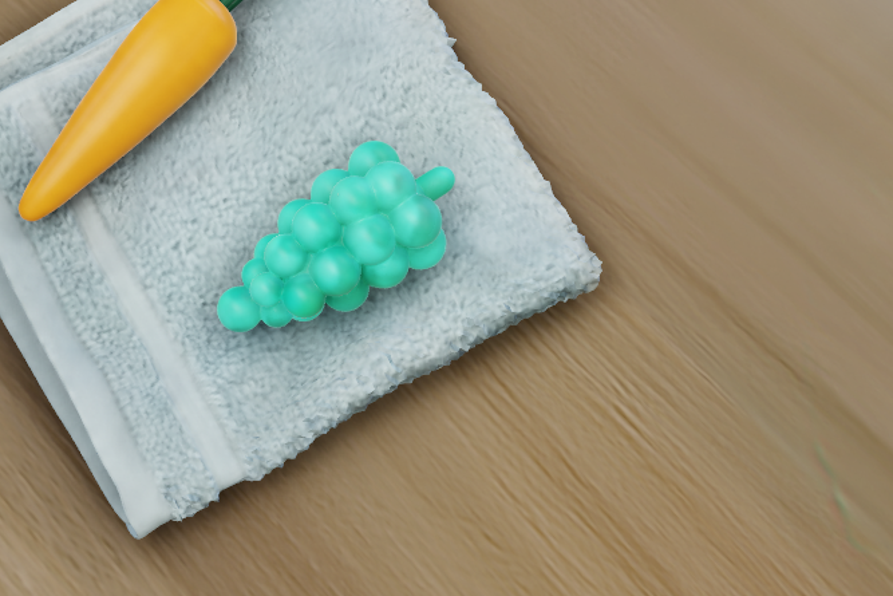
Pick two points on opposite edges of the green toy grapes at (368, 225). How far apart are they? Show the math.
Actual size ≈ 8.6 cm
Endpoints: (227, 329), (448, 167)
Apparent size = √((448 − 227)² + (329 − 167)²) = 274 px
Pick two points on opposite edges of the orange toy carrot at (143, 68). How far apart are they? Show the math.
Actual size ≈ 2.8 cm
Endpoints: (119, 46), (182, 104)
Apparent size = √((182 − 119)² + (104 − 46)²) = 86 px
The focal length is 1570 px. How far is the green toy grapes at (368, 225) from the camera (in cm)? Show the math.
Distance = focal length × actual size ÷ apparent size = 1570 × 8.6 ÷ 274 = 49.3 cm
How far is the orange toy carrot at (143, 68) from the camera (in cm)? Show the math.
Distance = focal length × actual size ÷ apparent size = 1570 × 2.8 ÷ 86 = 51.1 cm
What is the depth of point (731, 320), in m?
0.528
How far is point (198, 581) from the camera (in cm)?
48.9
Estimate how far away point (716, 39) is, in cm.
57.1
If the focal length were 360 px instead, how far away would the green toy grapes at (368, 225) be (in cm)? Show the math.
Distance = focal length × actual size ÷ apparent size = 360 × 8.6 ÷ 274 = 11.3 cm
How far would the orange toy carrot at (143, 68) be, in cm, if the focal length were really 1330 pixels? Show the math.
Distance = focal length × actual size ÷ apparent size = 1330 × 2.8 ÷ 86 = 43.3 cm
